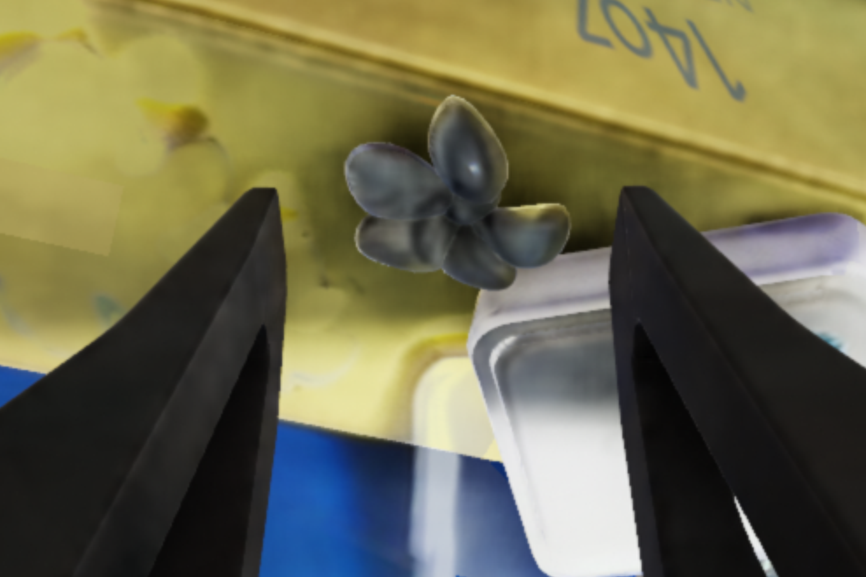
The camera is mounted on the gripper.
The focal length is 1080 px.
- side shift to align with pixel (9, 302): Left: 2 in.
